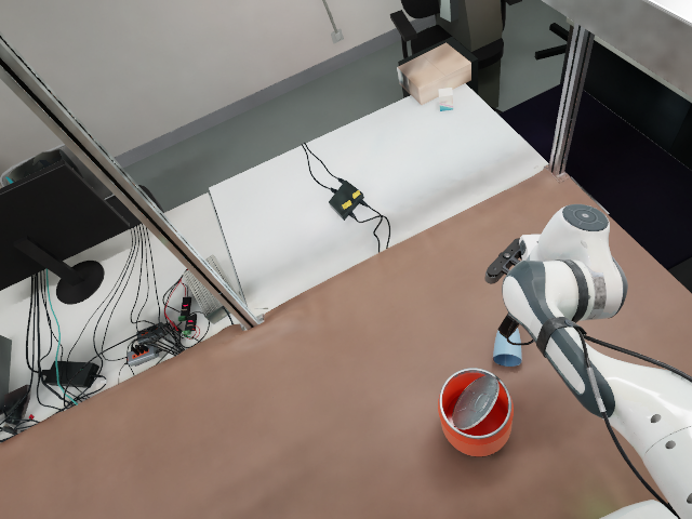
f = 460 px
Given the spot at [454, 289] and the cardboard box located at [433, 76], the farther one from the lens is the cardboard box located at [433, 76].
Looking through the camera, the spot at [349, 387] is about 1.4 m away.
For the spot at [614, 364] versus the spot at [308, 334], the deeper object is the spot at [308, 334].
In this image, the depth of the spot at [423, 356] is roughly 1.4 m.
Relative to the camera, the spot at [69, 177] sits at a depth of 1.6 m.
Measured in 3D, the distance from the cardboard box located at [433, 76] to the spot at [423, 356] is 1.2 m.
